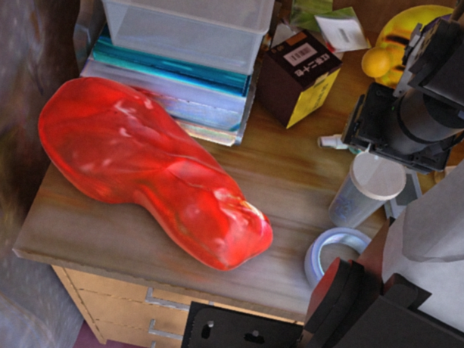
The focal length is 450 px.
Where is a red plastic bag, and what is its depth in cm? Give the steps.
Location: (102, 156)
Edges: (59, 87), (239, 265)
Span in the image = √((239 − 59)² + (265 − 87)²) = 253 px
Actual span ≈ 29.3 cm
Depth = focal length × actual span ÷ span in the image = 450 × 29.3 ÷ 253 = 52.1 cm
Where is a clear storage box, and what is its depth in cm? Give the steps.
Location: (226, 48)
Edges: (107, 23), (257, 54)
Span in the image = √((257 − 107)² + (54 − 23)²) = 153 px
Actual span ≈ 18.1 cm
Depth = focal length × actual span ÷ span in the image = 450 × 18.1 ÷ 153 = 53.2 cm
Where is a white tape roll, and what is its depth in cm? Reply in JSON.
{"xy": [356, 235], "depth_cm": 56.3}
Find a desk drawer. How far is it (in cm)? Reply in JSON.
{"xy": [159, 318], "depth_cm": 84.1}
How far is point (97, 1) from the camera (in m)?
0.56
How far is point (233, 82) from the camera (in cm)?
55.9
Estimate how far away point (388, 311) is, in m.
0.19
